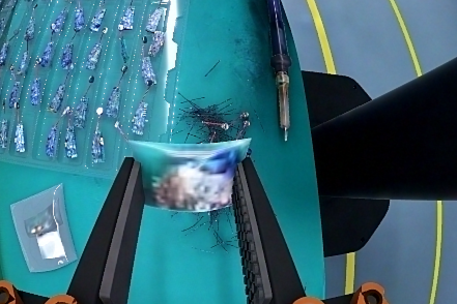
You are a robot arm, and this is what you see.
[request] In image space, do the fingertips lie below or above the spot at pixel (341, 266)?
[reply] The fingertips appear above the spot at pixel (341, 266) in the shot.
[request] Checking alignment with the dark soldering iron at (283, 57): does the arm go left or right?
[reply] I'm going with right.
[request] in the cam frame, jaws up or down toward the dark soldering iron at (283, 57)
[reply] Up in the wrist-cam view.
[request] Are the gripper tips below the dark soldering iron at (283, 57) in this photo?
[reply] Yes.
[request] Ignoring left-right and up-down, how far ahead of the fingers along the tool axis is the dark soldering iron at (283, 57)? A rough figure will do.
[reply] Still 14 cm.
